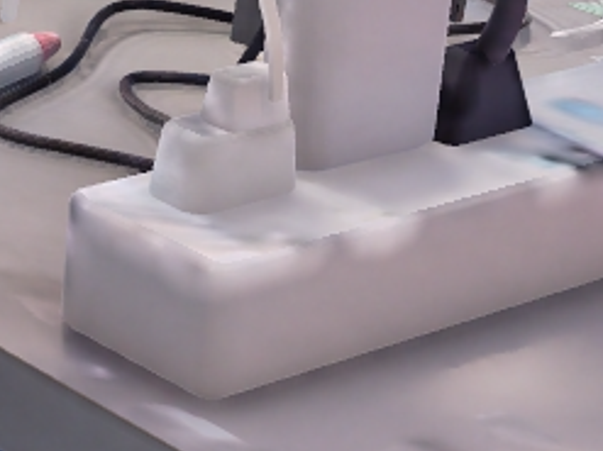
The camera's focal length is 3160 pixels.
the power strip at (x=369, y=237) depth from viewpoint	0.691 m
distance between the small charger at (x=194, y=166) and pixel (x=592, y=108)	0.135 m
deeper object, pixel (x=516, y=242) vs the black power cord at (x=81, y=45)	The black power cord at (x=81, y=45)
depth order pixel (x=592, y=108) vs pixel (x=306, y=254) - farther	Pixel (x=592, y=108)
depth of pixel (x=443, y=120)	0.746 m
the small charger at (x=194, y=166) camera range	0.686 m
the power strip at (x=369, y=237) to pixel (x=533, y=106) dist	0.101 m
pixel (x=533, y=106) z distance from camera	0.778 m
